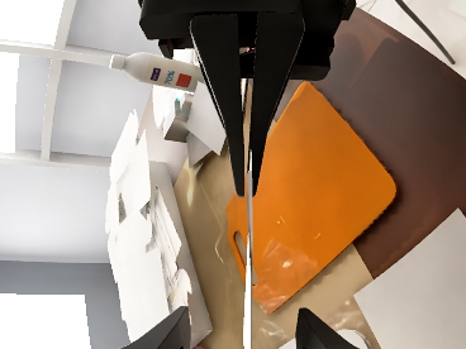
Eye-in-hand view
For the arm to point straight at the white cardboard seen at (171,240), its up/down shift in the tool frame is 4.5 inches down.
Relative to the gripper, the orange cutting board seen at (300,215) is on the right.
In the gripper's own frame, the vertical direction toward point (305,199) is down.
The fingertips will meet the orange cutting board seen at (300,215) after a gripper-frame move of 2.2 inches to the right, 1.8 inches down and 8.3 inches forward.
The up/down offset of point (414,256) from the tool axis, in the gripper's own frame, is 1.3 inches down.
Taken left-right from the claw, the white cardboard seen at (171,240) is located 3.9 inches to the left.
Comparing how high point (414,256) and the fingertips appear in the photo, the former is higher.
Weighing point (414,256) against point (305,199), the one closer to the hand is point (414,256).
